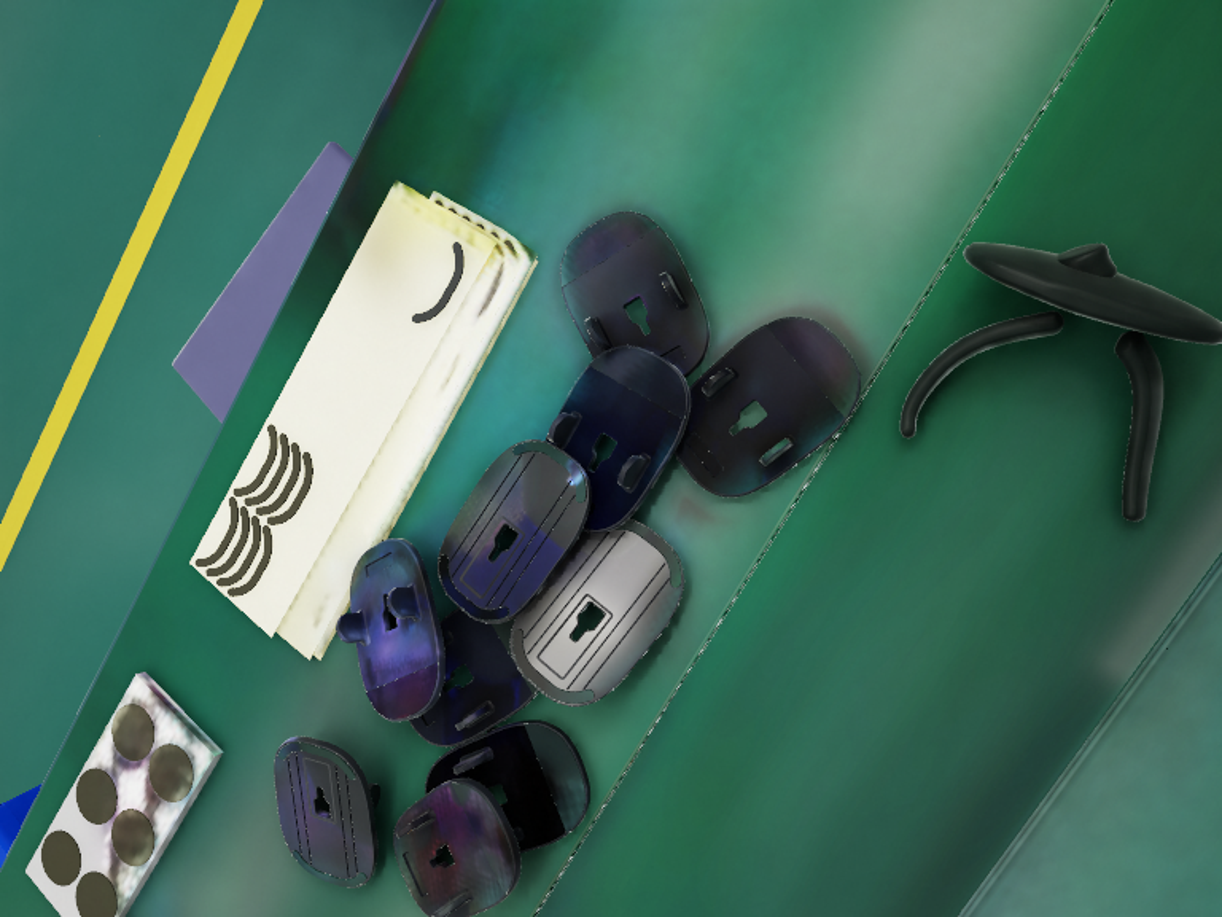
Operator: Sanity check: how long is the cream yellow sheets near 363,400 really?
Robot: About 35.5 cm.
Operator: What's the distance from my viewpoint to the cream yellow sheets near 363,400?
Robot: About 59.0 cm.
